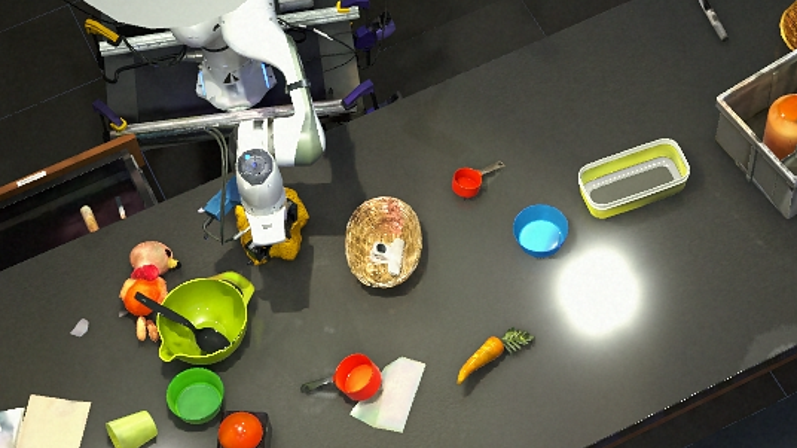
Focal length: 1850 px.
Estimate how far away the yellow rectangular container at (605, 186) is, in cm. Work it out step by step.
Physical size ≈ 24.6 cm
Edge pixels: (583, 196), (686, 159)
Size in pixels = sqrt((686 - 583)^2 + (196 - 159)^2) = 109 px
Depth = focal length * physical size / size in pixels = 1850 * 24.6 / 109 = 417.5 cm
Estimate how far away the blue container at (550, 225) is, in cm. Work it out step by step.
Physical size ≈ 11.3 cm
Edge pixels: (521, 248), (558, 211)
Size in pixels = sqrt((558 - 521)^2 + (248 - 211)^2) = 52 px
Depth = focal length * physical size / size in pixels = 1850 * 11.3 / 52 = 402.0 cm
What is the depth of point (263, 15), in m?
3.595
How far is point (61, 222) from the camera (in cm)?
422.3
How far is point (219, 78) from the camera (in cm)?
419.6
